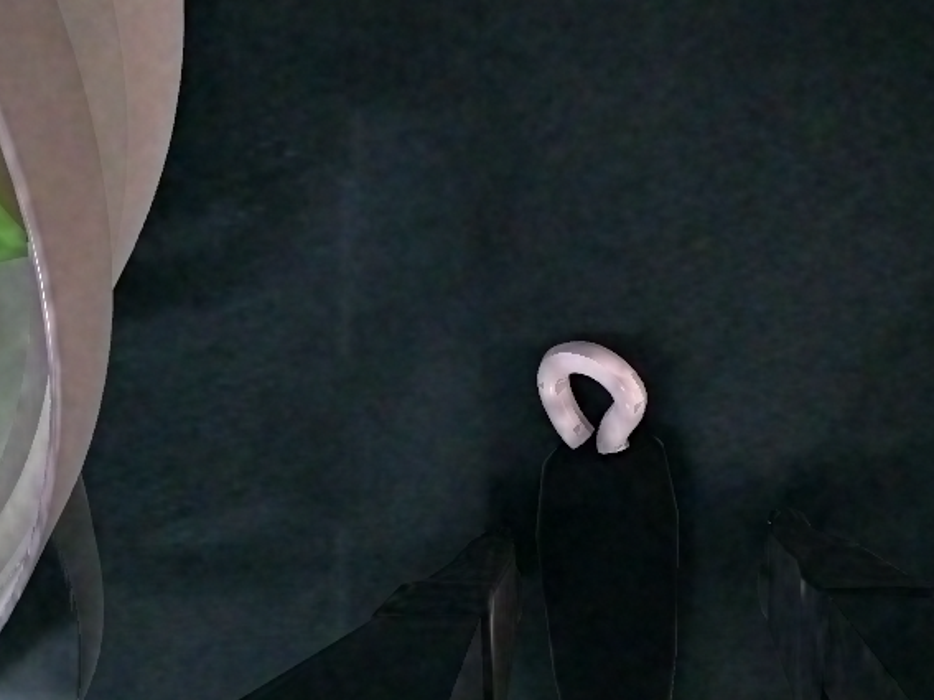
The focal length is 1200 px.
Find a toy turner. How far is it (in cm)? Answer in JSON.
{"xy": [630, 659], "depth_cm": 15.2}
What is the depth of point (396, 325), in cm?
13.3
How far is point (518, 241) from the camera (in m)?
0.127
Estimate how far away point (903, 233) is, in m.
0.126
